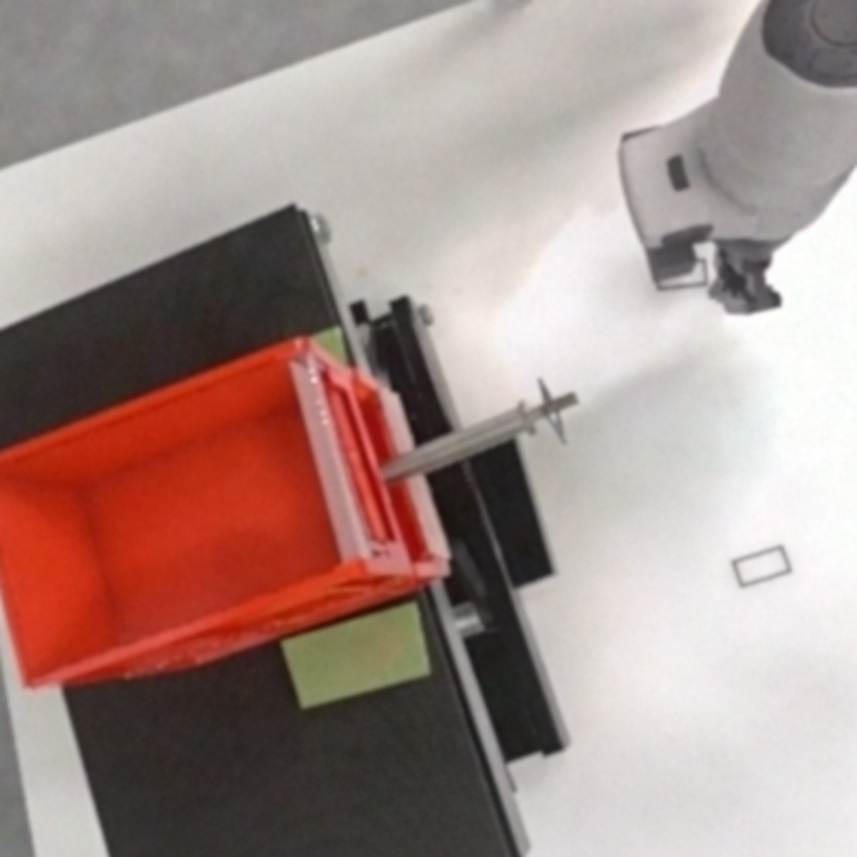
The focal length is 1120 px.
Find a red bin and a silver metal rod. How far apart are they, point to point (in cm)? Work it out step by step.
Red bin: at (150, 490), depth ≈ 56.0 cm
Silver metal rod: at (399, 468), depth ≈ 55.6 cm
Gap across the image ≈ 12.6 cm
Depth gap = 56.0 - 55.6 = 0.4 cm
Straight-line distance = √(gap across the image² + depth gap²) = √(12.6² + 0.4²) = 12.6 cm
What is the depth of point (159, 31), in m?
1.84
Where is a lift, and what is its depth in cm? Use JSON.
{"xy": [410, 794], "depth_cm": 60.4}
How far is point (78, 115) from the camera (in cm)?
185.8
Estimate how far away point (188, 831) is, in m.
0.63
